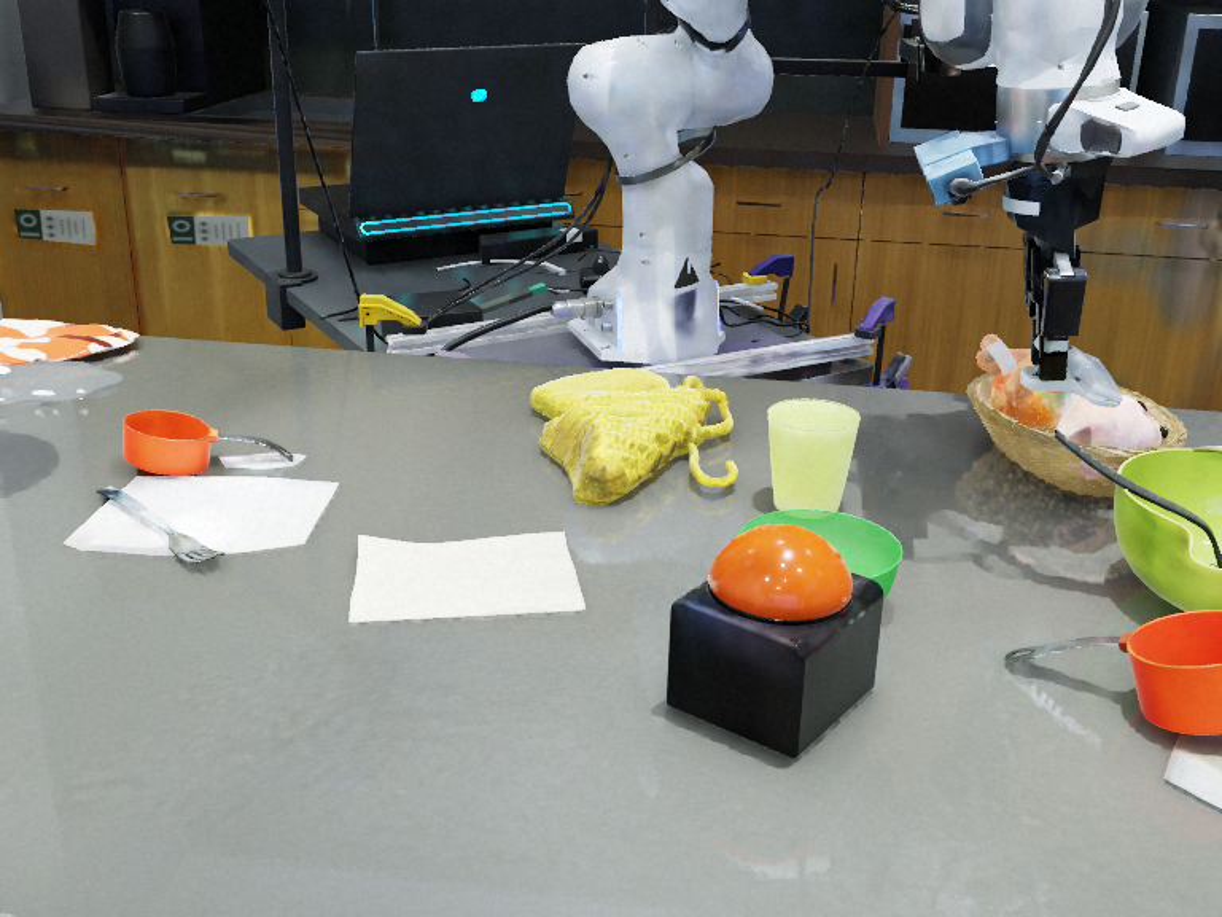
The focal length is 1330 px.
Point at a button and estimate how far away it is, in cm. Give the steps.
Position in the image: (770, 621)
Edges: (704, 721), (846, 564)
Apparent size = sqrt((846 - 704)^2 + (721 - 564)^2) = 212 px
Physical size: about 13.3 cm
Distance = focal length * physical size / apparent size = 1330 * 13.3 / 212 = 83.4 cm
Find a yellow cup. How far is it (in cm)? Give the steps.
Position in the image: (817, 472)
Edges: (770, 455), (851, 455)
Apparent size = 851 - 770 = 81 px
Physical size: about 6.7 cm
Distance = focal length * physical size / apparent size = 1330 * 6.7 / 81 = 110.0 cm
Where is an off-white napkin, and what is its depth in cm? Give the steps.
Position in the image: (422, 573)
Edges: (356, 578), (574, 568)
Apparent size = sqrt((574 - 356)^2 + (578 - 568)^2) = 218 px
Physical size: about 16.5 cm
Distance = focal length * physical size / apparent size = 1330 * 16.5 / 218 = 100.7 cm
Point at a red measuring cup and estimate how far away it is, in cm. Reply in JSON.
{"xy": [1186, 680], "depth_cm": 80.6}
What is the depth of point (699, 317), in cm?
166.7
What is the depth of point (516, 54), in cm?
212.4
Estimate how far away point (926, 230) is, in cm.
293.6
